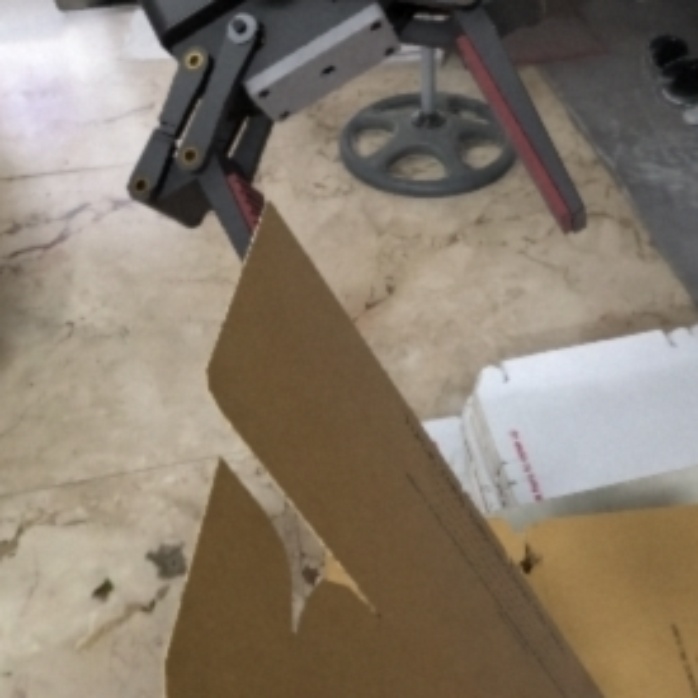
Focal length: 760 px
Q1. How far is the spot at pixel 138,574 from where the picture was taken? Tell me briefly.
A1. The distance between the lens and the spot at pixel 138,574 is 51.5 in.

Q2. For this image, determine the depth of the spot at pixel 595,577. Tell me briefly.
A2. The camera is separated from the spot at pixel 595,577 by 15.8 in.

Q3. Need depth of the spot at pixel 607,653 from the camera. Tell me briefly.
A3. In this image, the depth of the spot at pixel 607,653 is roughly 14.8 in.

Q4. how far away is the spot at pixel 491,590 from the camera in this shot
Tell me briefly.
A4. From the viewpoint of this photo, the spot at pixel 491,590 is 8.3 in away.

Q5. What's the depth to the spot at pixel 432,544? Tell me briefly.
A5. The camera is separated from the spot at pixel 432,544 by 7.1 in.

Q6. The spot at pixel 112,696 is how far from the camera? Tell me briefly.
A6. The distance from the camera to the spot at pixel 112,696 is 46.5 in.

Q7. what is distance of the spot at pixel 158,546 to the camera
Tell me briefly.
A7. From where the picture was taken, the spot at pixel 158,546 is about 52.7 in away.

